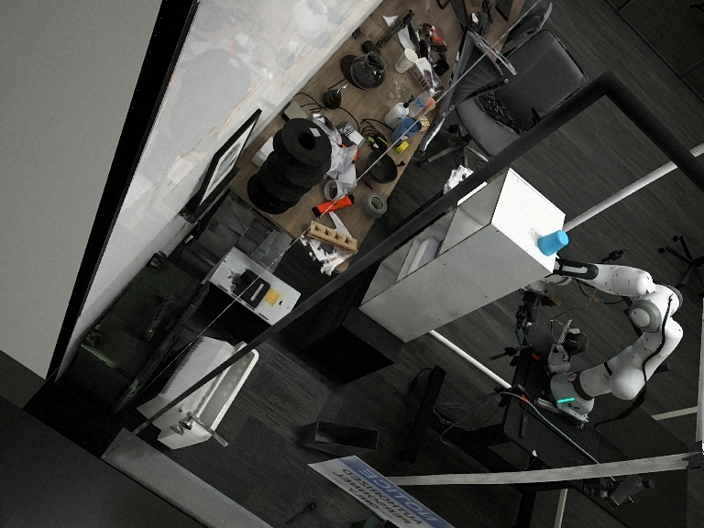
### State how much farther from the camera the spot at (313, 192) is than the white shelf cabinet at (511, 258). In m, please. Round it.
0.5

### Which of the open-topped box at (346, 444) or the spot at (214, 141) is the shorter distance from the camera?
spot at (214, 141)

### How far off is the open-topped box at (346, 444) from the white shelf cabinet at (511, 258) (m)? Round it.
1.4

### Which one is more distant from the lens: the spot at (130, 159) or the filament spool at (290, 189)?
filament spool at (290, 189)

